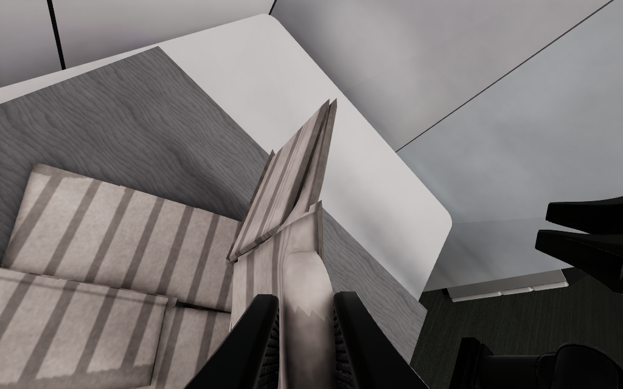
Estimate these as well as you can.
| the point at (38,169) camera depth | 24.5cm |
| the point at (514,275) distance from lens | 70.9cm |
| nearer the camera, the point at (607,209) or the point at (163,277) | The point at (163,277) |
| range to the point at (201,154) | 32.9cm |
| farther from viewpoint the point at (74,194) vs the point at (471,126) | The point at (471,126) |
